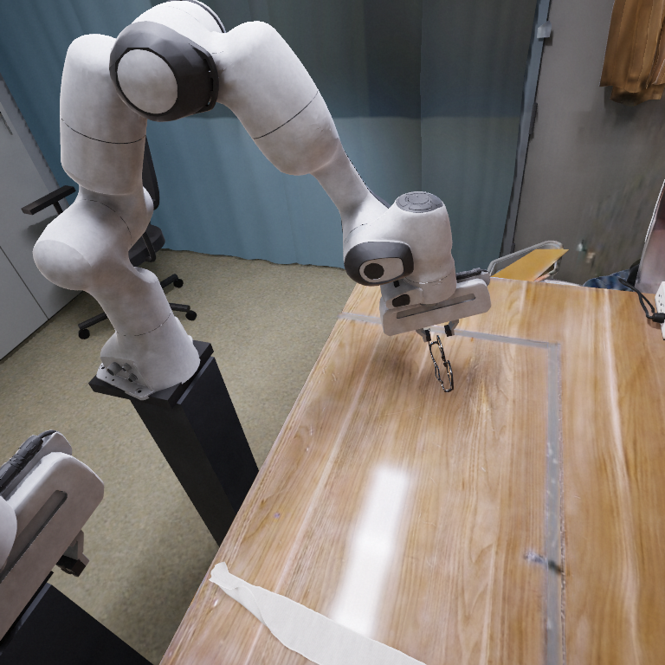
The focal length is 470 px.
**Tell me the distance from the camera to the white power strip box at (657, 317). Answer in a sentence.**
I'd say 37.4 inches.

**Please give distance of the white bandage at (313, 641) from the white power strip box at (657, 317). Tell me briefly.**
Estimated: 34.2 inches.

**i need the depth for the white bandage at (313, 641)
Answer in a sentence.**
That's 24.3 inches.

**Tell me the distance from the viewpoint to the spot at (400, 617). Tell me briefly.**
Approximately 24.7 inches.

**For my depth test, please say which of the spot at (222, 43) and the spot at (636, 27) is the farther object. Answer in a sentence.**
That's the spot at (636, 27).

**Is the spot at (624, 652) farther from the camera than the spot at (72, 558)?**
yes

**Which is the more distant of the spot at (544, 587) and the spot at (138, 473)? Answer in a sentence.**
The farther one is the spot at (138, 473).

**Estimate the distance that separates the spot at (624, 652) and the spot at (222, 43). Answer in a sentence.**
I'd say 34.6 inches.

